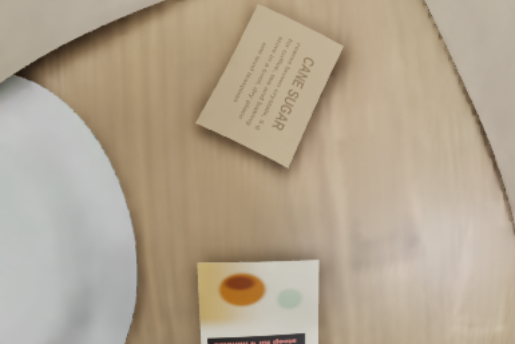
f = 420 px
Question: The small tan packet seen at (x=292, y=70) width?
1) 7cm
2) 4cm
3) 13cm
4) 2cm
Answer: 2

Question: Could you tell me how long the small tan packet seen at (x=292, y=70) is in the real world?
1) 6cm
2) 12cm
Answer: 1

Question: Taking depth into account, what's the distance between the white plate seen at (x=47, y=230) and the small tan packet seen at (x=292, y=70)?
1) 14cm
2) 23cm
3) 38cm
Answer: 1

